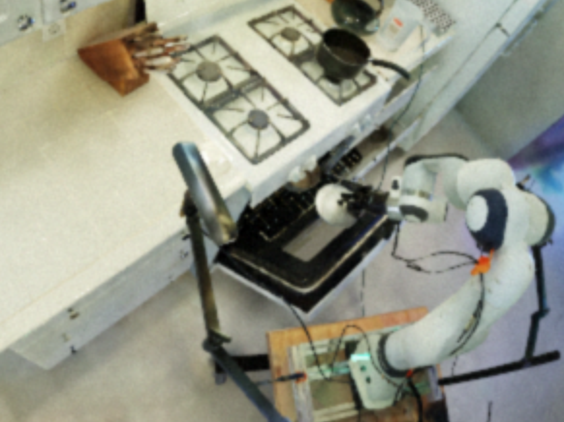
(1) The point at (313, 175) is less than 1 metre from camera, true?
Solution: no
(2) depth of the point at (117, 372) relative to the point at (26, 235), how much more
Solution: approximately 0.76 metres
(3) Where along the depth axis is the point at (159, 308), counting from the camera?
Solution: approximately 1.85 metres
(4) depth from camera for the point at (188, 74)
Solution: approximately 1.27 metres
